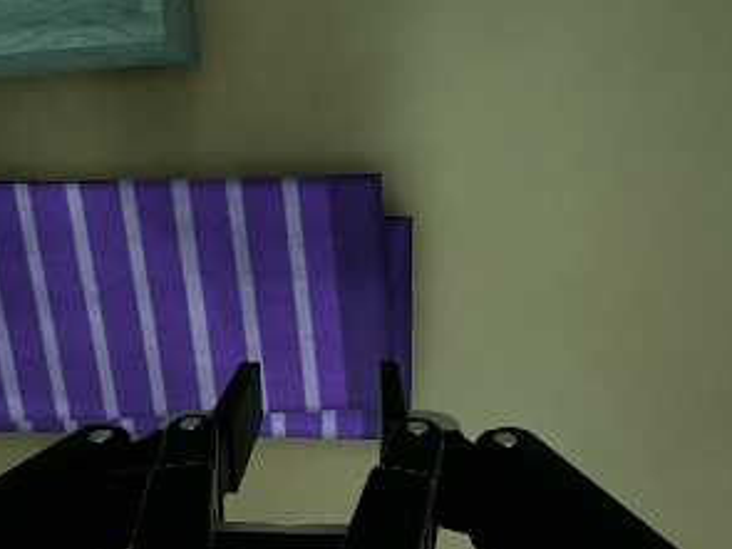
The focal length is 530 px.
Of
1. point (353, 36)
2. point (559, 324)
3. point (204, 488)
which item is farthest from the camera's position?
point (559, 324)

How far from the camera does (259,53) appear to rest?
24.1 centimetres

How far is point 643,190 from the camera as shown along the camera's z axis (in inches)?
9.67

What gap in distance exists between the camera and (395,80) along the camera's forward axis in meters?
0.241

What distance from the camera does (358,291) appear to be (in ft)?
0.817

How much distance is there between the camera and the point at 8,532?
0.296ft

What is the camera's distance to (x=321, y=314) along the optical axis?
25.2cm

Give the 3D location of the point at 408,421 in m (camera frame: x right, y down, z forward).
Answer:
(0.010, 0.034, 0.122)

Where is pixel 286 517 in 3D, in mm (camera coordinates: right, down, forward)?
(-44, 133, 283)

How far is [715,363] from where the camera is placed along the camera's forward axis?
259 millimetres

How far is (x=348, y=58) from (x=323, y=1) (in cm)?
2.6

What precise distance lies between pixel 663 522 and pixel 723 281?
0.127 metres

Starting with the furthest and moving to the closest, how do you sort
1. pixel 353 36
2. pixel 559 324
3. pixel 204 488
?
pixel 559 324
pixel 353 36
pixel 204 488

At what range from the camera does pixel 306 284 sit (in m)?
0.249

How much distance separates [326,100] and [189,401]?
161mm

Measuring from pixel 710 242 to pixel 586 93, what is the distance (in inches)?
3.50

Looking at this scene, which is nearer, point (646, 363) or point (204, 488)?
point (204, 488)

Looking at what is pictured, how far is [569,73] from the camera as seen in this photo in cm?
23.8

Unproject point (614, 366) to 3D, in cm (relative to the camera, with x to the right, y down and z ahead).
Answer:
(12.0, 4.5, 26.1)

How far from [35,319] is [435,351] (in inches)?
7.88

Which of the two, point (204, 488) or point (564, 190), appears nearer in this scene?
point (204, 488)

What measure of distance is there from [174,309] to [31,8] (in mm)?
149

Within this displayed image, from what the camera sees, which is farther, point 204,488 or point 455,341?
point 455,341
